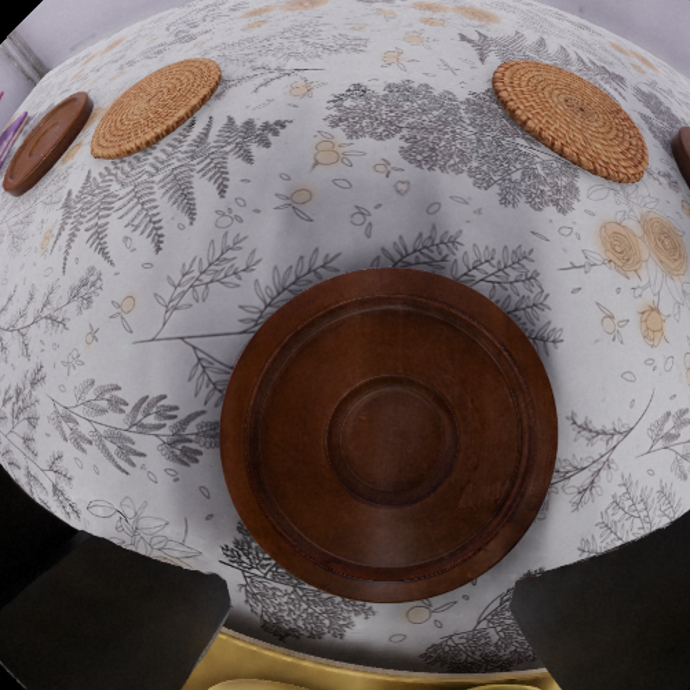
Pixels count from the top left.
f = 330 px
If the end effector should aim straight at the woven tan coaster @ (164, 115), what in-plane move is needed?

Needs 11.8 cm to the left and 20.3 cm up to point at the woven tan coaster @ (164, 115).

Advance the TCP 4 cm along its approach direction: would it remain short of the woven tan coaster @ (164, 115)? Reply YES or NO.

YES.

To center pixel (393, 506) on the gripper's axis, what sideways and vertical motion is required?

Shift it 0.7 cm to the right and 1.7 cm up.

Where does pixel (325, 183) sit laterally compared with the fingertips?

Roughly 1.8 cm to the left for pixel (325, 183).

